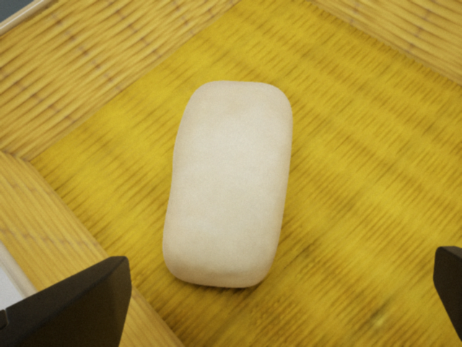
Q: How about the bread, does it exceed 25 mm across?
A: yes
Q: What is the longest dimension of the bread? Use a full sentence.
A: The object referred to as the bread is roughly 106 mm long.
